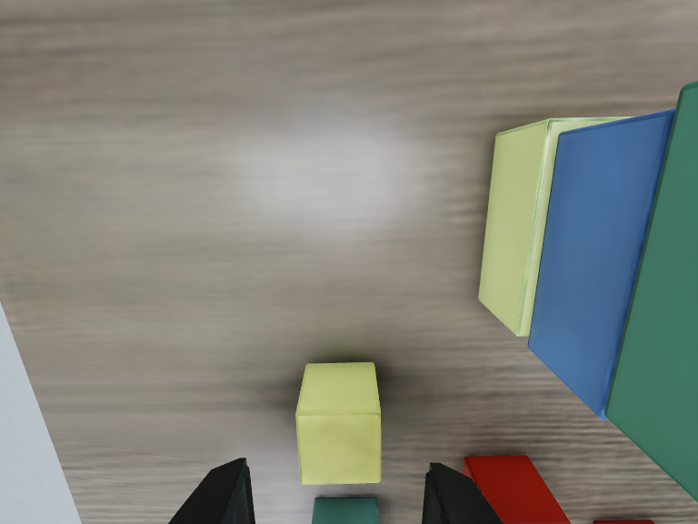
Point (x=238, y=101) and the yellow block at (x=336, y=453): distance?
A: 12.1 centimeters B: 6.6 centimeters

A

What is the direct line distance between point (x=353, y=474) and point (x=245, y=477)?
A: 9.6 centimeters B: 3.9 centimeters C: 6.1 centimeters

B

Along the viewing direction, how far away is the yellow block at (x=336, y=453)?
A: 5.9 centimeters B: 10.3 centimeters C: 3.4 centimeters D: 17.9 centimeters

B

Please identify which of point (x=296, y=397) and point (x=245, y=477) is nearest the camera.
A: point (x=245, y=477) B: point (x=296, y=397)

A

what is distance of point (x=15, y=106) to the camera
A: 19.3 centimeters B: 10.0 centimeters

B

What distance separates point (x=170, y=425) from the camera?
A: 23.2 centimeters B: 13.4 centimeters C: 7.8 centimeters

B

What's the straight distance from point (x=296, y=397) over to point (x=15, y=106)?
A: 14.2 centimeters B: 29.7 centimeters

A

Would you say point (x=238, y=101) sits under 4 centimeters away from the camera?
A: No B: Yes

A

